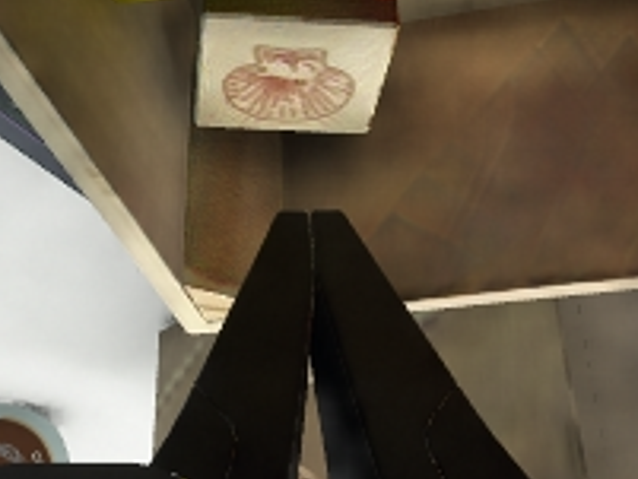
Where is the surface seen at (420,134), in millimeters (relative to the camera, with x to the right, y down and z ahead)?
(17, -18, 188)

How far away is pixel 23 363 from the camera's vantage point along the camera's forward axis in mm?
354

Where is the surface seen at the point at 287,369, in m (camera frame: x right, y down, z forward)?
(-0.003, 0.013, 0.112)

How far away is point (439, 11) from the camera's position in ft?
0.650

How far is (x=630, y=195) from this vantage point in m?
0.175

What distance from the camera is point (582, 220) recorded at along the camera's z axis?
175 millimetres

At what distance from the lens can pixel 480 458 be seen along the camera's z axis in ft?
0.340

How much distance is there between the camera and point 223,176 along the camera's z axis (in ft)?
0.598

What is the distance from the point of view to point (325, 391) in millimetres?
129

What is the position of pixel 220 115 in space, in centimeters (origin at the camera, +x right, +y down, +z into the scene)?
(-1.6, -2.0, 17.7)

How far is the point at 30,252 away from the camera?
0.939 ft

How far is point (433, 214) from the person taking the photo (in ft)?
0.593
